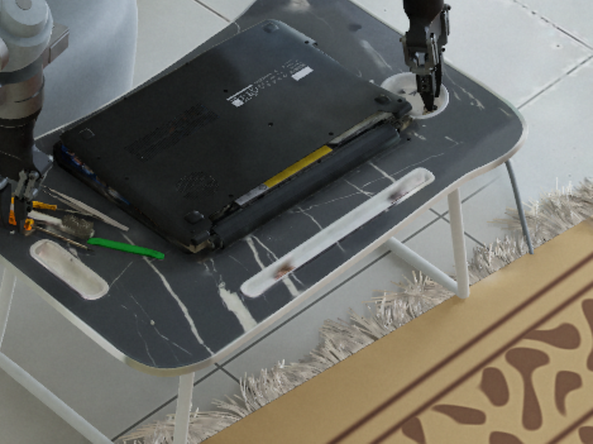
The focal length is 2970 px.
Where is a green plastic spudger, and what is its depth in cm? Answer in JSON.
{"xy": [115, 247], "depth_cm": 339.1}
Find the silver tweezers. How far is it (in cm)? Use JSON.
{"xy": [80, 204], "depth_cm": 343.4}
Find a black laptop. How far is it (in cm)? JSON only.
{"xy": [167, 132], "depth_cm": 350.3}
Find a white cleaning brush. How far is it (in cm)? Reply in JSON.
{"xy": [66, 225], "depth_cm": 340.8}
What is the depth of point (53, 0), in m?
3.743
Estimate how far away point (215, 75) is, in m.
3.581
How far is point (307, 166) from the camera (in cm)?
347.5
